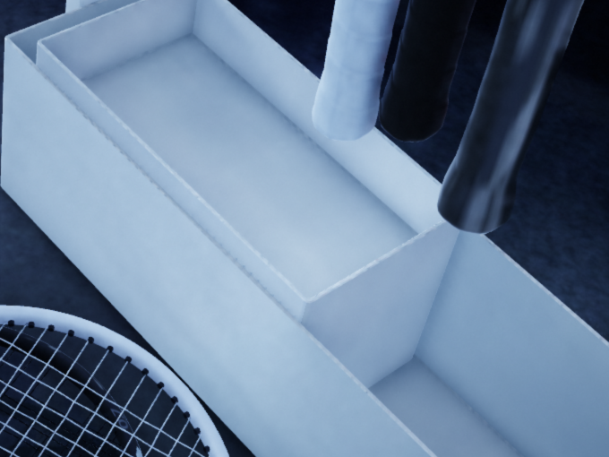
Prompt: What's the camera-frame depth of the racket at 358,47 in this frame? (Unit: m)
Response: The depth is 0.546 m.

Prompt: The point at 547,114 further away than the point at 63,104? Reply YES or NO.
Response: YES

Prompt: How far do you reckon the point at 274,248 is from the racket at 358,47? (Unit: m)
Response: approx 0.109 m

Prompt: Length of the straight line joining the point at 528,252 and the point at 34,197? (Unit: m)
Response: approx 0.259 m

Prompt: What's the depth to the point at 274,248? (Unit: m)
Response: 0.614 m, roughly.

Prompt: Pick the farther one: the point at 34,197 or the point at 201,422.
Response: My answer is the point at 34,197.

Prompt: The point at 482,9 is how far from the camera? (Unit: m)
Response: The point at 482,9 sits about 0.888 m away.

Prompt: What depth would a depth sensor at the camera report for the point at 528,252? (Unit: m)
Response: Its depth is about 0.747 m.

